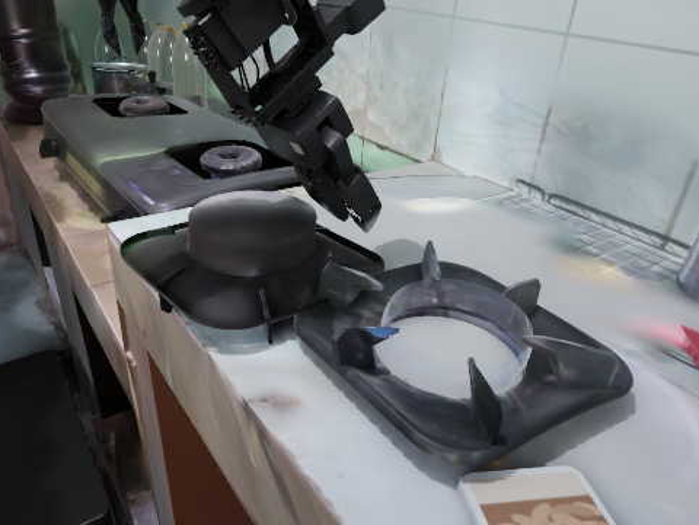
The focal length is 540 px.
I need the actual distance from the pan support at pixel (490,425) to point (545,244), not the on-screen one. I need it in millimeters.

405 mm

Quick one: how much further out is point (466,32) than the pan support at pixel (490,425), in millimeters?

509 mm

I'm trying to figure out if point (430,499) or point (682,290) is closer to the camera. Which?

Point (430,499)

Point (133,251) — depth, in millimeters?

563 mm

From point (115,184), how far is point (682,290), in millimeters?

847 mm

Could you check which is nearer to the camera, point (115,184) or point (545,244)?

Point (545,244)

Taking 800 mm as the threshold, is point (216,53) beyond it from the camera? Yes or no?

No

